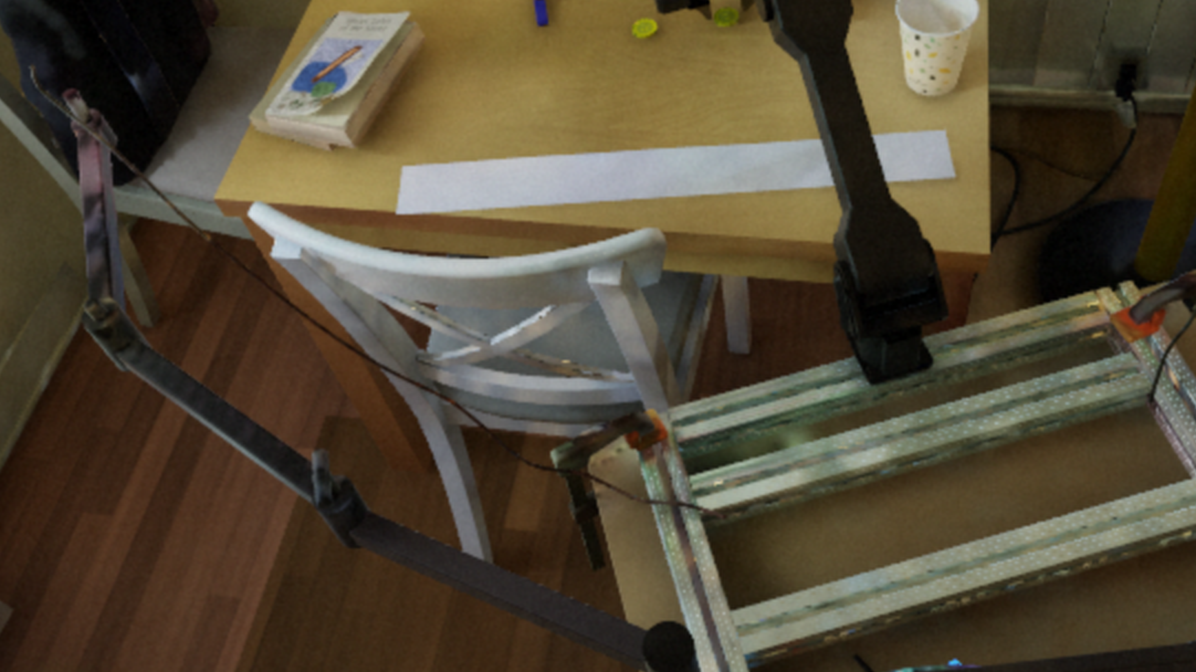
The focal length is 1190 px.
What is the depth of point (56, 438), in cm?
215.2
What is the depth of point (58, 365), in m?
2.257
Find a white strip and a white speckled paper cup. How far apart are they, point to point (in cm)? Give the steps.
White strip: at (682, 177), depth ~ 135.8 cm
White speckled paper cup: at (938, 12), depth ~ 136.8 cm
Difference in the image plane ~ 35.2 cm
Depth difference = 136.8 - 135.8 = 1.0 cm
Distance = sqrt(difference in the image plane**2 + depth difference**2) = sqrt(35.2**2 + 1.0**2) = 35.2 cm
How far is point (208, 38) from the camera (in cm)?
196.4
